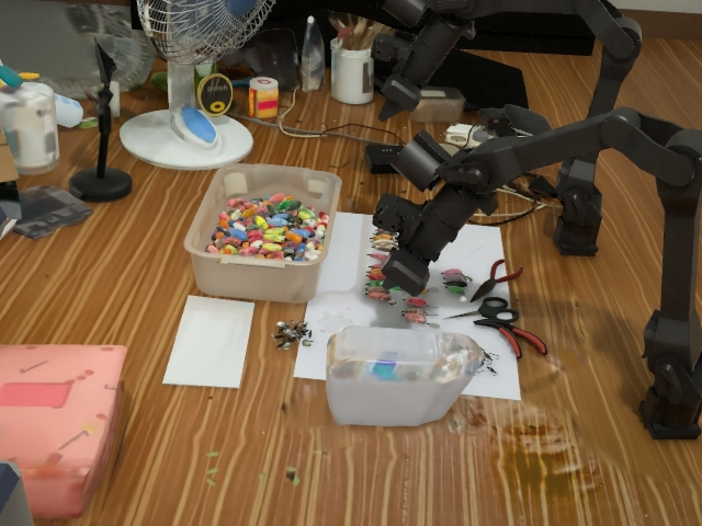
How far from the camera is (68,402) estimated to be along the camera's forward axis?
1041mm

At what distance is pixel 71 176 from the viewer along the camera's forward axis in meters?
1.655

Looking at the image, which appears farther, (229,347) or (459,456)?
(229,347)

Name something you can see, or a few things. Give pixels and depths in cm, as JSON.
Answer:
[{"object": "black stand", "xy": [90, 183], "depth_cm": 163.1}, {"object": "translucent plastic tub", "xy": [240, 179], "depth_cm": 159.5}, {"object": "white cylindrical container", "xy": [351, 66], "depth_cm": 205.8}, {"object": "white desk fan", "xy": [168, 148], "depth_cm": 177.2}, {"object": "white rectangular sheet", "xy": [193, 361], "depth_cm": 126.2}, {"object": "orange jar", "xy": [262, 107], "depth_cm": 194.3}]

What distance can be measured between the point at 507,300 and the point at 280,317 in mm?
364

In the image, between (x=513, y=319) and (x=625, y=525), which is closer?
(x=625, y=525)

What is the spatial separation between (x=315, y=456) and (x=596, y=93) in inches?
29.09

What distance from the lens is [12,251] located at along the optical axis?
1.468 metres

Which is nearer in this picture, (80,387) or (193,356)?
(80,387)

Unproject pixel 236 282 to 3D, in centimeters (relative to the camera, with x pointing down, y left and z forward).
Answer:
(2.9, 17.2, 137.4)

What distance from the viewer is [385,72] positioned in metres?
2.201

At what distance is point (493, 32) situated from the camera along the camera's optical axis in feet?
8.071

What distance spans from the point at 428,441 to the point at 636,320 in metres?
0.463

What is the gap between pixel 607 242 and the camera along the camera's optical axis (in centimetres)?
163.3

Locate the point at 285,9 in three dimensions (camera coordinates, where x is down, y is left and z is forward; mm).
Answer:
(-660, 169, 2374)

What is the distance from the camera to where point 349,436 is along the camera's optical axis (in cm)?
116.0

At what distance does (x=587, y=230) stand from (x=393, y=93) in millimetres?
415

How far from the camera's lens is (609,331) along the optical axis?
139.7cm
